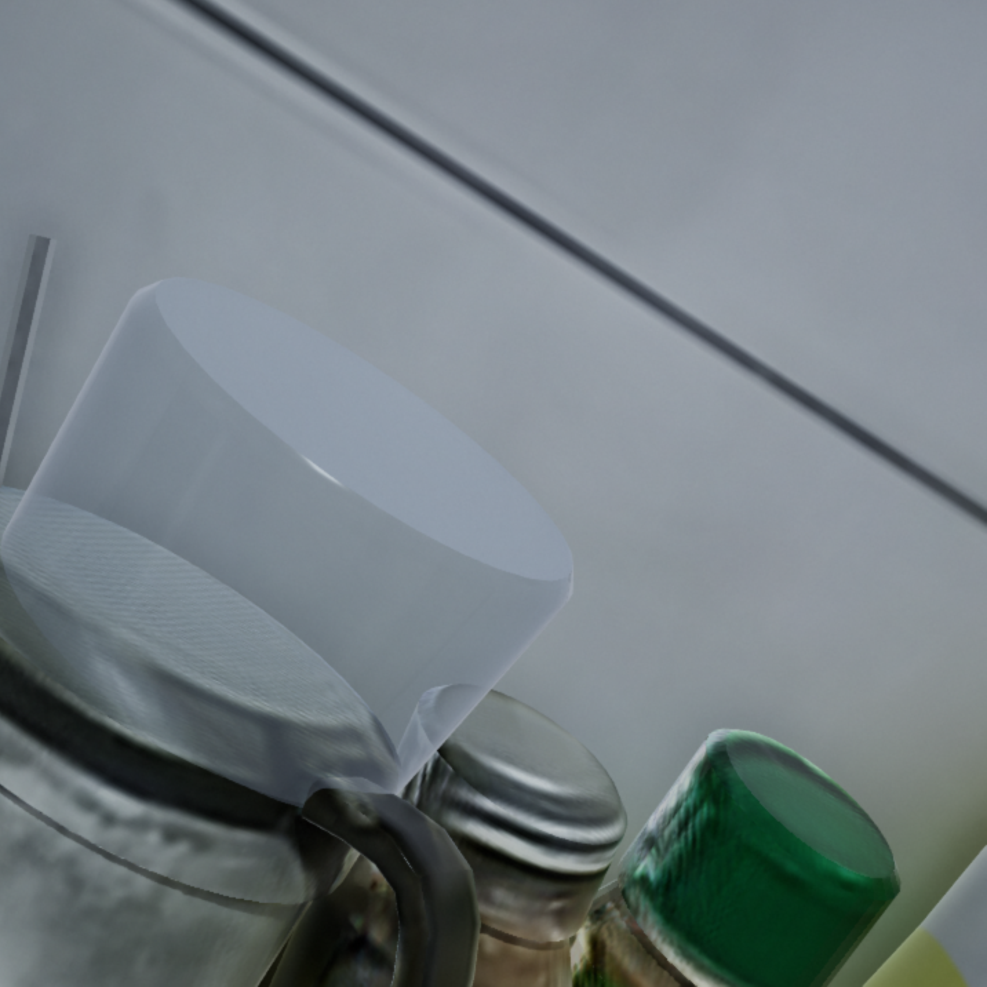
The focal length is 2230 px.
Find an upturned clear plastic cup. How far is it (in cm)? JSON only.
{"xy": [352, 592], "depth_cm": 27.2}
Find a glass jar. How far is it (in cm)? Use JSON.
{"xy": [50, 851], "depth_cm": 28.4}
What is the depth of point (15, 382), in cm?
32.1
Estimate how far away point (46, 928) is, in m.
0.29
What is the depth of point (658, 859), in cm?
35.5
